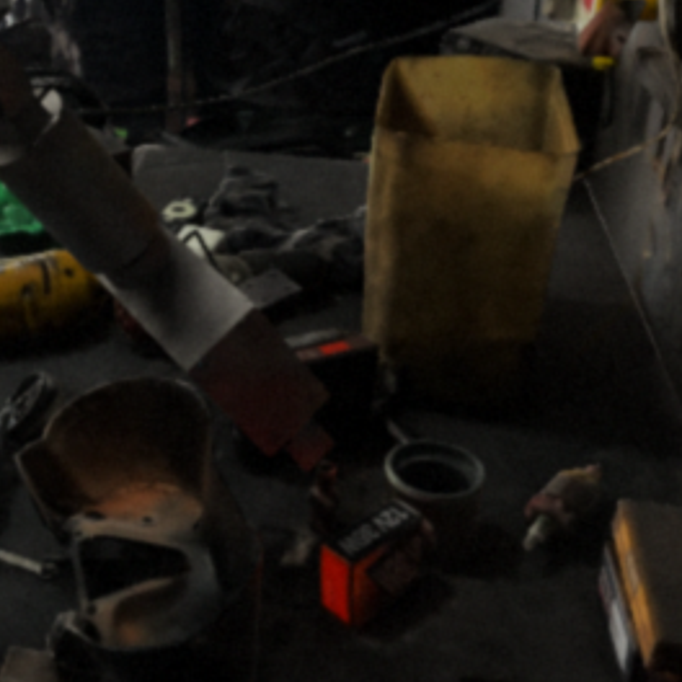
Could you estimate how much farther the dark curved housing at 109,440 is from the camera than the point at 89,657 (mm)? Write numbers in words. one hundred thirty-eight millimetres
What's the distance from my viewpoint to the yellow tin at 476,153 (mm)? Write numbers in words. seven hundred forty-seven millimetres
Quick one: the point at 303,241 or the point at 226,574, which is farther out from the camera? the point at 303,241
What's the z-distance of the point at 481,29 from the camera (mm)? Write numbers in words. one thousand one hundred seventy-three millimetres
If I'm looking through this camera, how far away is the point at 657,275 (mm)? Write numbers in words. nine hundred seventy-five millimetres
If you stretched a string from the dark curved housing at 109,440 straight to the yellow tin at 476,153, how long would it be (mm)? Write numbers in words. three hundred ten millimetres
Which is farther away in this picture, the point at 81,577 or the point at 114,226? the point at 81,577
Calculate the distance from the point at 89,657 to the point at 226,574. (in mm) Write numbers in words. one hundred two millimetres
